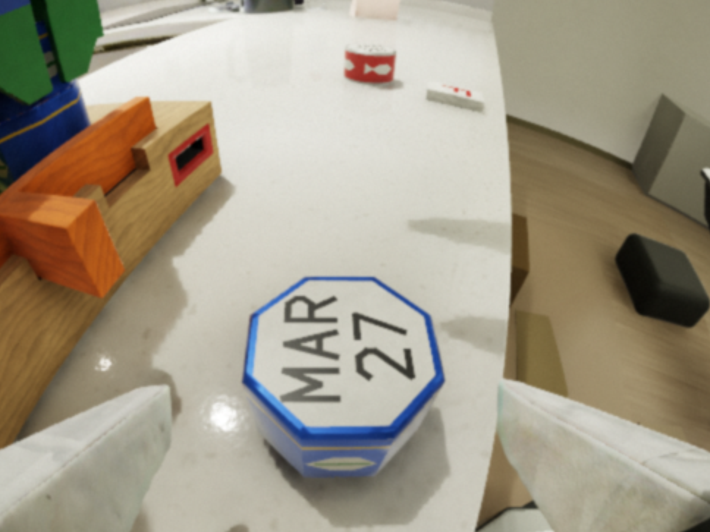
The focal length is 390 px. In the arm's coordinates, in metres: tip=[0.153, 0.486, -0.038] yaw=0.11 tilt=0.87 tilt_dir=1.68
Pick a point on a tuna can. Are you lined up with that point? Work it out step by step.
Tuna can: at (357, 68)
Spot straight below the gripper: (337, 426)
Gap right in the picture ≈ 0.037 m
Gap up in the picture ≈ 0.372 m
Picture right, in the arm's axes = (cos(yaw), sin(yaw)) = (cos(0.11), sin(0.11)) = (0.994, 0.110)
Picture up, in the arm's axes = (-sin(yaw), cos(yaw)) = (-0.110, 0.994)
Move = gap right * picture right + gap up * picture up = 0.037 * (0.994, 0.110) + 0.372 * (-0.110, 0.994) = (-0.004, 0.374) m
New position = tip + move = (0.153, 0.486) + (-0.004, 0.374) = (0.149, 0.860) m
Distance to move = sqrt((-0.004)^2 + 0.374^2) = 0.374 m
Lined up (within 0.02 m)? 0.374 >= 0.02, so no
